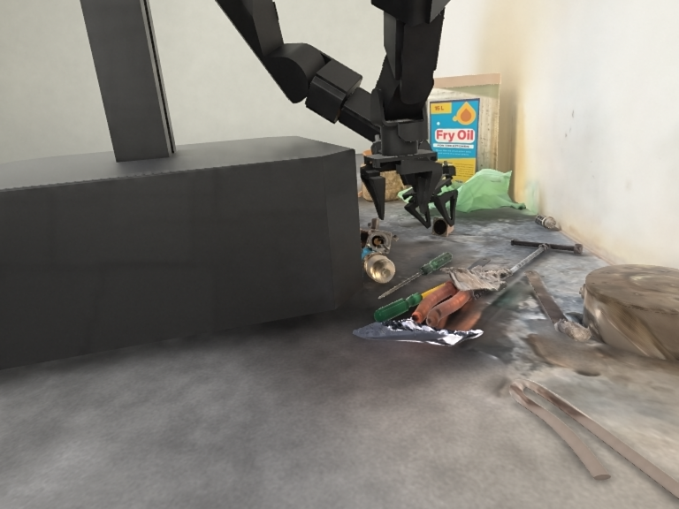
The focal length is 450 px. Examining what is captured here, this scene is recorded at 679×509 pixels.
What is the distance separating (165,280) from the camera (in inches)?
21.73

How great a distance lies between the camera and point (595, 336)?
0.57 metres

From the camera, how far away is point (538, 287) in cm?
73.3

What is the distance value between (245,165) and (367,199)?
975mm

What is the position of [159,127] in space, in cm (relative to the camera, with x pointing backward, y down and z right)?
(-71.1, -20.0, -28.4)

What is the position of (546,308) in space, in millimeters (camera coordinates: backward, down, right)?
(-659, 80, 304)

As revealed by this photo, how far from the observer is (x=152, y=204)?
523 millimetres

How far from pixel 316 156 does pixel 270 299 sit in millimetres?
194

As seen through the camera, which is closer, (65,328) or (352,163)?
(65,328)

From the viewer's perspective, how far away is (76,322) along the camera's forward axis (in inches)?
21.22

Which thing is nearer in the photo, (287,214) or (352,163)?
(287,214)

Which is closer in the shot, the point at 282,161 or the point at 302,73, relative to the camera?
the point at 282,161

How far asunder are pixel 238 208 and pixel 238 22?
22.03 inches

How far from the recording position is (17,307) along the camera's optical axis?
0.52 meters

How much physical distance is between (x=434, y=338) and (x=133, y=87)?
1.887ft

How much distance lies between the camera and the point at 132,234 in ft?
1.73

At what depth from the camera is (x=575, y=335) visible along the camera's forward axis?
56.7 cm
